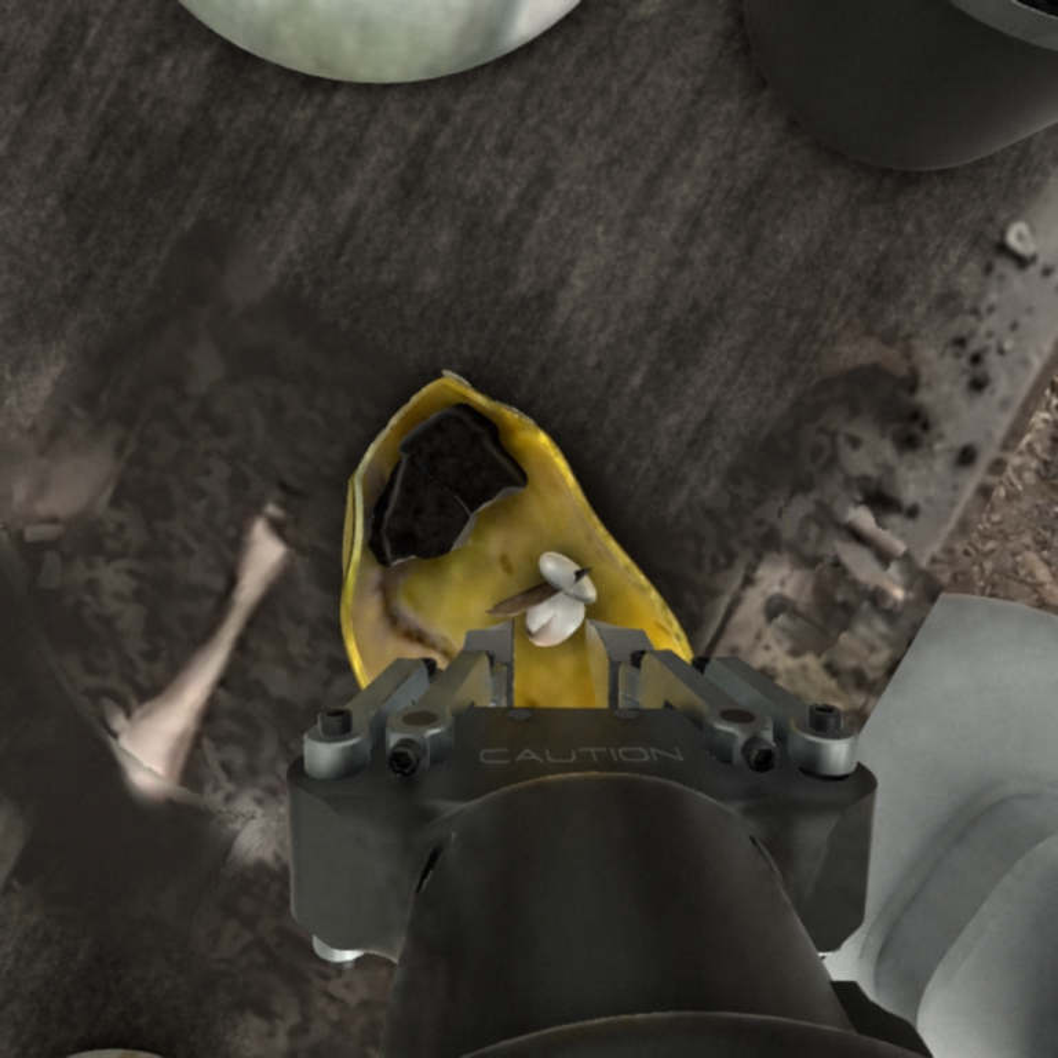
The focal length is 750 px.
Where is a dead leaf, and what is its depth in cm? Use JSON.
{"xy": [513, 602], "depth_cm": 23.4}
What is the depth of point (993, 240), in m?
0.239
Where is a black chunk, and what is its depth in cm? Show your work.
Location: (484, 464)
Opposite edges: (424, 420), (515, 494)
Size in the image = √((515 - 424)² + (494 - 420)²) = 117 px
Actual size ≈ 3.5 cm
Distance from the camera = focal length · actual size / size in the image = 750 · 3.5 / 117 = 22.4 cm
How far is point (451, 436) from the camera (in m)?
0.220
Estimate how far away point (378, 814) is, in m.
0.107
